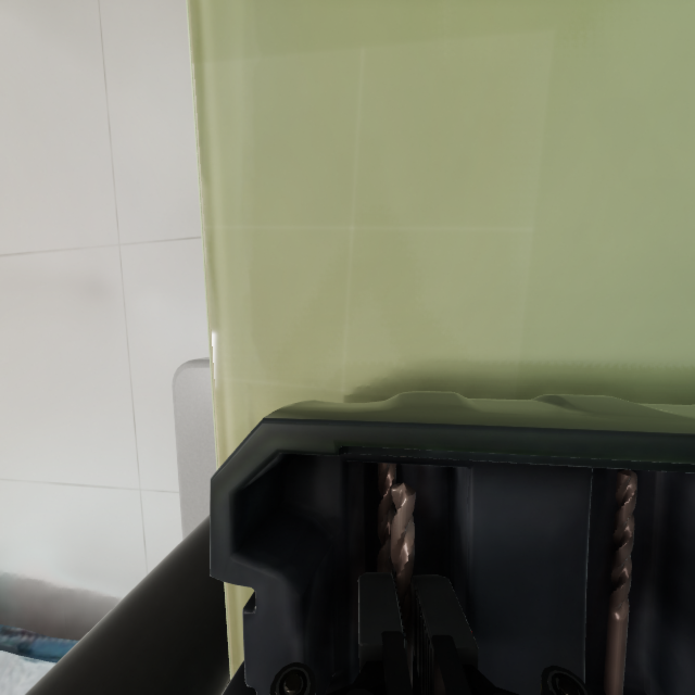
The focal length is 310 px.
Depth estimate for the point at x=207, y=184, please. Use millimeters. It's about 111 millimeters away.
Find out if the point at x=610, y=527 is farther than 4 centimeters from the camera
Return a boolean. true
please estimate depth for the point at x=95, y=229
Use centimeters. Approximately 98.7 centimeters.
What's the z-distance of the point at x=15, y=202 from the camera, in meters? Close to 1.034 meters.
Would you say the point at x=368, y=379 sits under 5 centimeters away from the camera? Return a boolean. false
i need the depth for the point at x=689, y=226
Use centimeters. It's roughly 8.7 centimeters from the lens.
